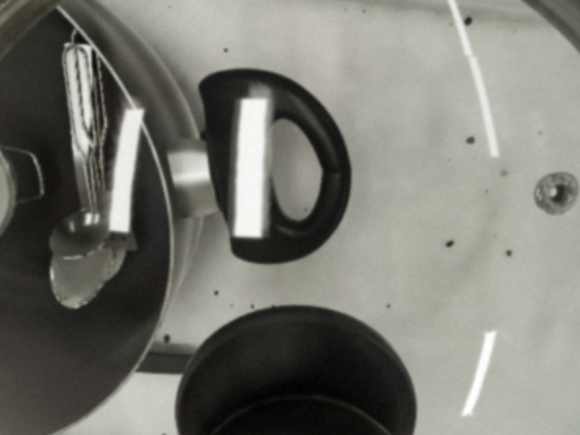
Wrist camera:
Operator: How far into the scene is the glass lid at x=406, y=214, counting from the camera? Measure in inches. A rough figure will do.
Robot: It's 3 inches away.
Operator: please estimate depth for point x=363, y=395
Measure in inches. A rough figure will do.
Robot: About 3 inches from the camera.
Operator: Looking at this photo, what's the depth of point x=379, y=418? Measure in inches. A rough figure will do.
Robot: I'd estimate 3 inches.
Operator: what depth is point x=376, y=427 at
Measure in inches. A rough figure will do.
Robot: About 3 inches.
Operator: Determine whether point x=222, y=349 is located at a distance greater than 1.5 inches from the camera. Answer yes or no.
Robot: Yes
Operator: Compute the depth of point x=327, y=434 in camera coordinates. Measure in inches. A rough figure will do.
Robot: Estimated at 3 inches.
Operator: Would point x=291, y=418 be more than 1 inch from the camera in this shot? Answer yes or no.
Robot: Yes
